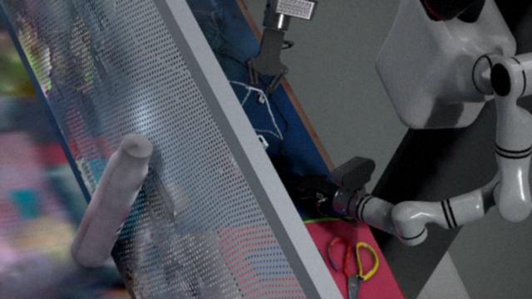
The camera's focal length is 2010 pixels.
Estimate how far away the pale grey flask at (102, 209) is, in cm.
386.5
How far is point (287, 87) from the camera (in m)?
4.50
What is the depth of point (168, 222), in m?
3.79
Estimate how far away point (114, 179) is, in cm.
378.2
